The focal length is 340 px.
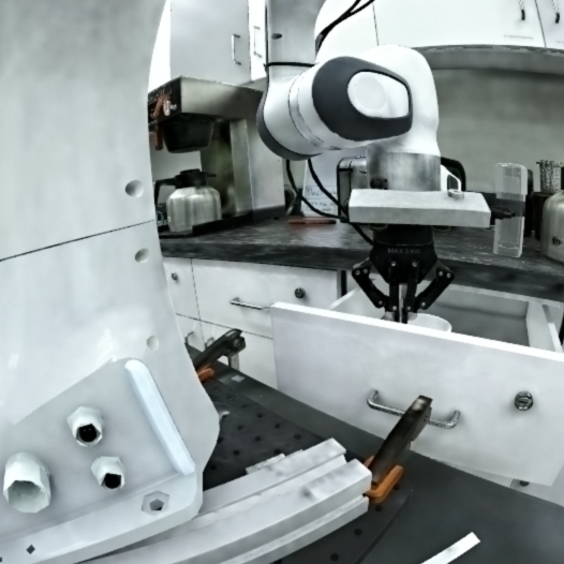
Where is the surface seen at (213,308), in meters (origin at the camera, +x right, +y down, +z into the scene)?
(-0.167, 0.063, 0.808)

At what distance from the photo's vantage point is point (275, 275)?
66.8cm

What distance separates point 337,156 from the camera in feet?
3.599

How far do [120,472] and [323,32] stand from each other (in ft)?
1.612

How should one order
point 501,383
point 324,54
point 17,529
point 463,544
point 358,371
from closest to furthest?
point 17,529
point 463,544
point 501,383
point 358,371
point 324,54

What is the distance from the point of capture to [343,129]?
277 millimetres

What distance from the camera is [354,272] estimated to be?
1.306 feet

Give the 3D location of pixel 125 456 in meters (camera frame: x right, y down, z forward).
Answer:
(-0.079, 0.084, 0.138)

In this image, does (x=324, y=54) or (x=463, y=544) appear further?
(x=324, y=54)

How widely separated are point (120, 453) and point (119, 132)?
15.3cm

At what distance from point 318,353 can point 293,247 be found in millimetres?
260

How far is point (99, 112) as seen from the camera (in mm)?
120

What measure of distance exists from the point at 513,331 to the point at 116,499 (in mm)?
728

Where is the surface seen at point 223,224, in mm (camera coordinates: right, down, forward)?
(-165, -164, 933)

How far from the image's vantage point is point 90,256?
5.12 inches

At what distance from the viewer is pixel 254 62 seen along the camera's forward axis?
2.845 ft

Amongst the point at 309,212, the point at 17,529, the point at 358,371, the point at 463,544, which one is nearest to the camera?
the point at 17,529

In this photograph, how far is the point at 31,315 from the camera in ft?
0.381

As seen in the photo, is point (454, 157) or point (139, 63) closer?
point (139, 63)

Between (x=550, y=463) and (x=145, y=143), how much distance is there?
467mm

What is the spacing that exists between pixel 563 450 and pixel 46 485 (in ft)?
1.446

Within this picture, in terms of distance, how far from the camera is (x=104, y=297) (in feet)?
0.448

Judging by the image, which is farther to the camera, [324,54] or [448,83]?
[448,83]
